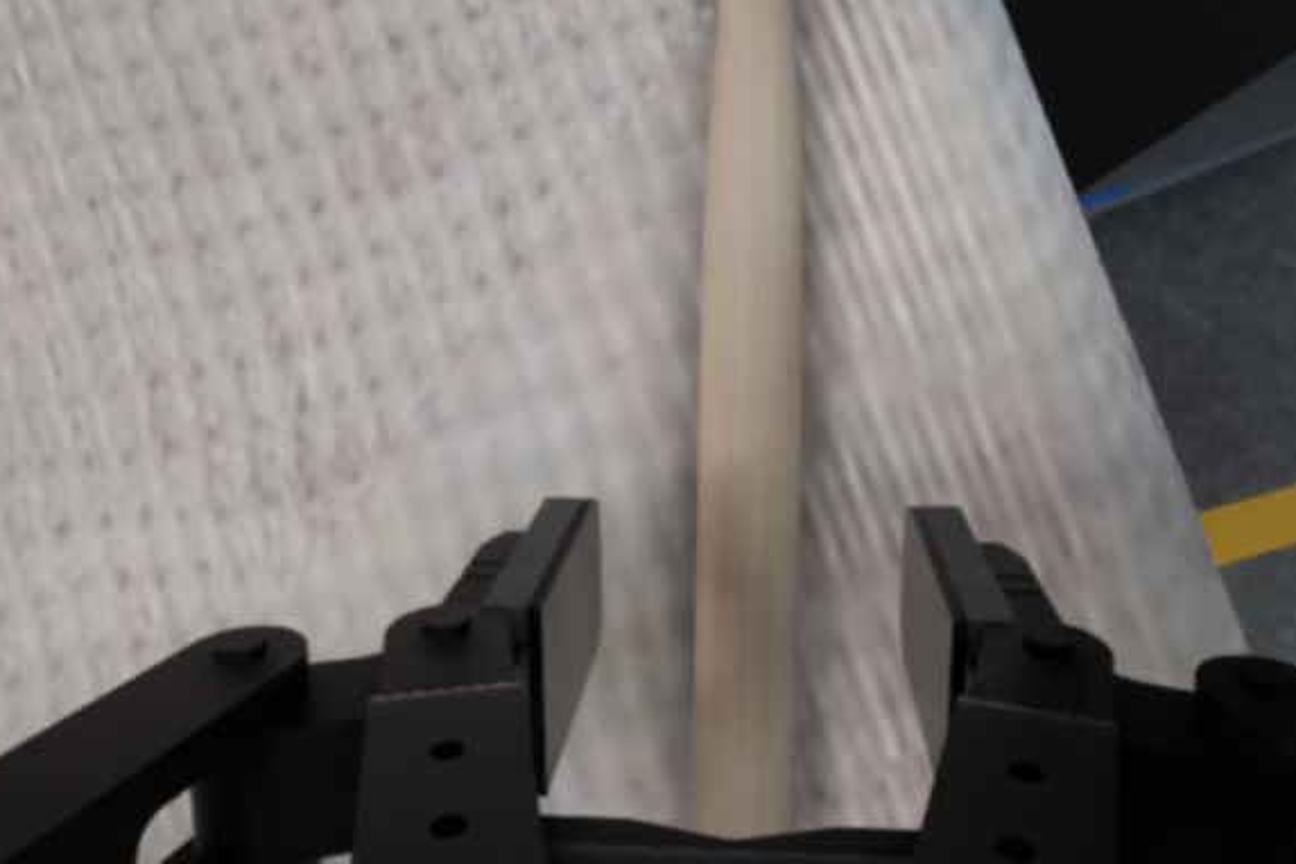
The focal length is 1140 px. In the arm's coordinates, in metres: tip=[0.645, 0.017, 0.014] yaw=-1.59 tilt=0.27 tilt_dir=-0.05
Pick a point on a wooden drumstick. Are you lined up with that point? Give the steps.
Wooden drumstick: pixel (742, 82)
Where the gripper would land: (750, 554)
Offset right in the image ~ -0.002 m
Offset up in the image ~ 0.077 m
Image right, in the arm's axes = (cos(yaw), sin(yaw)) = (cos(-1.59), sin(-1.59)) = (-0.019, -1.000)
Image up, in the arm's axes = (-sin(yaw), cos(yaw)) = (1.000, -0.019)
Move = offset right * image right + offset up * image up = -0.002 * (-0.019, -1.000) + 0.077 * (1.000, -0.019) = (0.077, 0.001) m
Goal = tip + move = (0.645, 0.017) + (0.077, 0.001) = (0.722, 0.018) m
Distance to move = sqrt(0.077**2 + 0.001**2) = 0.077 m
Lined up (within 0.02 m)? 0.077 >= 0.02, so no
